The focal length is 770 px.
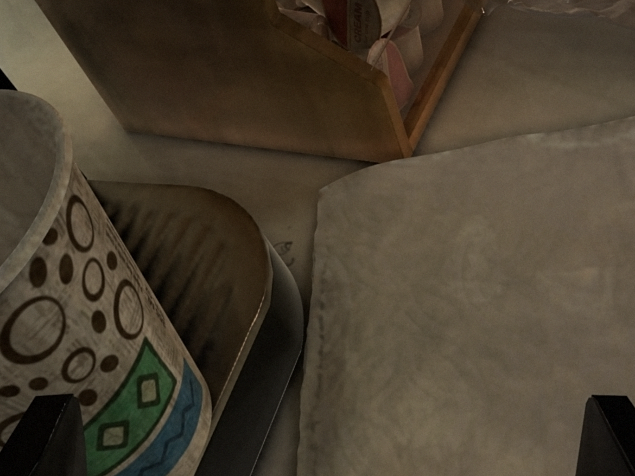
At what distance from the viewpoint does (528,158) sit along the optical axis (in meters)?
0.323

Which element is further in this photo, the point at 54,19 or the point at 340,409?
the point at 54,19

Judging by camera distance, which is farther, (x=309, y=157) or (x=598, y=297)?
(x=309, y=157)

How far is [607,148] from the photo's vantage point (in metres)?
0.313

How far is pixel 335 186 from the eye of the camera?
1.159ft

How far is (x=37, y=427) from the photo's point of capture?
4.75 inches

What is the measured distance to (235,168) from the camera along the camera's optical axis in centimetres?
39.0

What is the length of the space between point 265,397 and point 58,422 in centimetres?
16.5

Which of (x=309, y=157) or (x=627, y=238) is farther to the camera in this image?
(x=309, y=157)

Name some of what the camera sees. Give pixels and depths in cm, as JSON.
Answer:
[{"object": "drip tray", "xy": [285, 316], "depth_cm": 29.3}]

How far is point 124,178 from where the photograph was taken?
413 mm

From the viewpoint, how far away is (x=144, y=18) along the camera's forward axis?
34.8 centimetres

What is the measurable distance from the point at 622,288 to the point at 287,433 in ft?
0.434

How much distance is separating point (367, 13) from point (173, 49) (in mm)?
91

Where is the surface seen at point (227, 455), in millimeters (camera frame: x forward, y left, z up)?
(264, 31, -74)

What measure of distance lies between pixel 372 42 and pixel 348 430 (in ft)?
0.562

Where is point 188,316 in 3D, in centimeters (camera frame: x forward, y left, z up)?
(28.6, 4.8, -2.9)

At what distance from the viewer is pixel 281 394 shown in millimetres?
292
